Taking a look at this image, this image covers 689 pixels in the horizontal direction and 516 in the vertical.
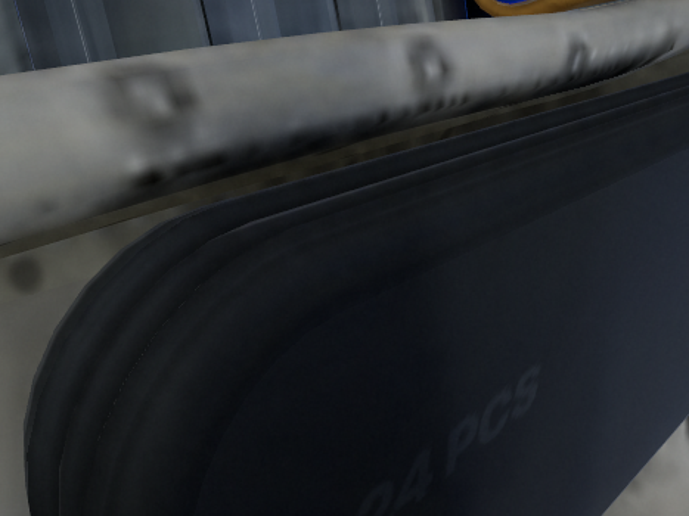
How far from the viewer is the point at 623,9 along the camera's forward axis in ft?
0.527

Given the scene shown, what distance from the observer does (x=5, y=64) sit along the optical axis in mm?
150

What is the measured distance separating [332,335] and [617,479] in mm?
128

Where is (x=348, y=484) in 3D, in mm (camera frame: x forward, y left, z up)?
(81, 0, -25)

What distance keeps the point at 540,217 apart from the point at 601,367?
5.2cm

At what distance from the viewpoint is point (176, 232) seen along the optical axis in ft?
0.239

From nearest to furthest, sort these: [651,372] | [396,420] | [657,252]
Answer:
[396,420] < [657,252] < [651,372]

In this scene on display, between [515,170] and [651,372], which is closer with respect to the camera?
[515,170]

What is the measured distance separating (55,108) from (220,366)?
0.095 feet

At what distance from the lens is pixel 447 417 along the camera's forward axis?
0.095m

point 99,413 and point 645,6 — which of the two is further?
point 645,6

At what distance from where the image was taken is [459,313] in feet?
0.290

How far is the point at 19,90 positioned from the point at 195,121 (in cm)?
1.8

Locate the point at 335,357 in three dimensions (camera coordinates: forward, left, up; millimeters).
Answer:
(72, 1, -10)

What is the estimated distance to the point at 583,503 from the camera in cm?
15.6

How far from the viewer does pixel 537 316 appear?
0.349 ft

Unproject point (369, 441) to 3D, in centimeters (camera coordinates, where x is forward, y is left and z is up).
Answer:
(8.2, -0.3, -2.1)

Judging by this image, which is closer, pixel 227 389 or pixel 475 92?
pixel 227 389

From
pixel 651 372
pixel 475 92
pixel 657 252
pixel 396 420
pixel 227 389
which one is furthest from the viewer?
pixel 651 372

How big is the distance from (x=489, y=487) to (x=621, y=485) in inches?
3.15

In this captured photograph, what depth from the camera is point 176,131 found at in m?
0.076

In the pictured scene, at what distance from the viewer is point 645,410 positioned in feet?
0.562

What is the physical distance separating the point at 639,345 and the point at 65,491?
12.0cm
